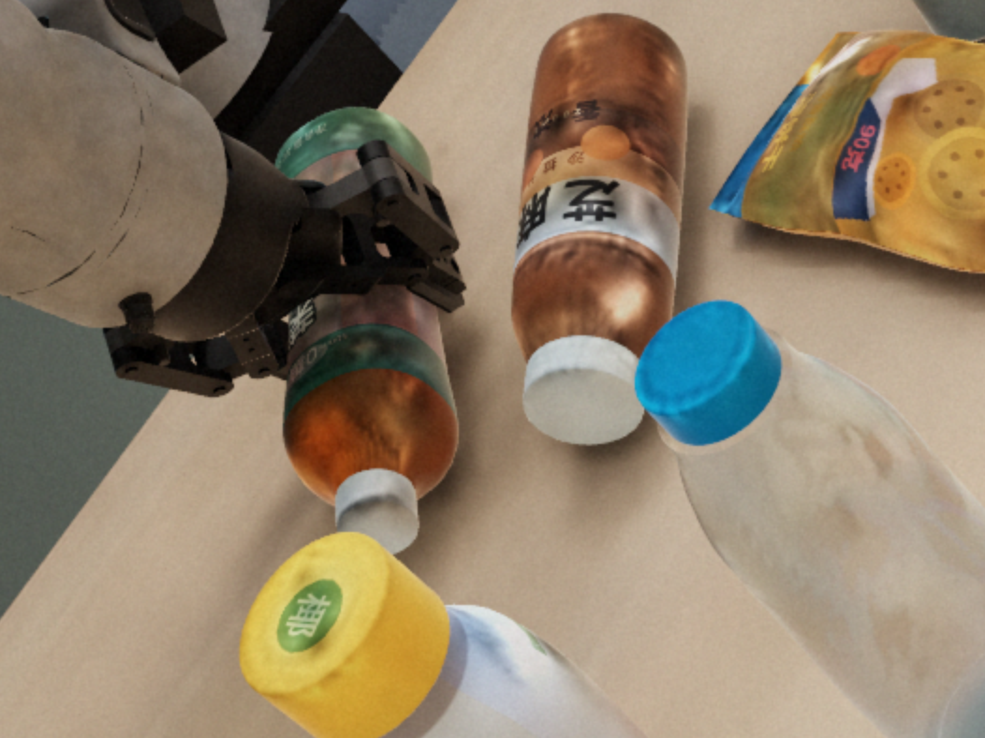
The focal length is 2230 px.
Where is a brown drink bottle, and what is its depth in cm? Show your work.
Pixel: (626, 221)
Endpoints: (522, 184), (681, 196)
Size in the image = √((681 - 522)² + (196 - 184)²) = 159 px
Actual size ≈ 5.9 cm
Depth = focal length × actual size / size in the image = 2230 × 5.9 / 159 = 82.7 cm
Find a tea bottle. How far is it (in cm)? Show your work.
Pixel: (349, 353)
Endpoints: (284, 399), (451, 388)
Size in the image = √((451 - 284)² + (399 - 388)²) = 167 px
Actual size ≈ 6.2 cm
Depth = focal length × actual size / size in the image = 2230 × 6.2 / 167 = 82.8 cm
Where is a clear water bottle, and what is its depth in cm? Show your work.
Pixel: (821, 480)
Endpoints: (803, 651), (973, 496)
Size in the image = √((973 - 803)² + (651 - 496)²) = 230 px
Actual size ≈ 5.8 cm
Depth = focal length × actual size / size in the image = 2230 × 5.8 / 230 = 56.2 cm
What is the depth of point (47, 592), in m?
0.971
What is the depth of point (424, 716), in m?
0.480
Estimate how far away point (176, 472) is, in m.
0.966
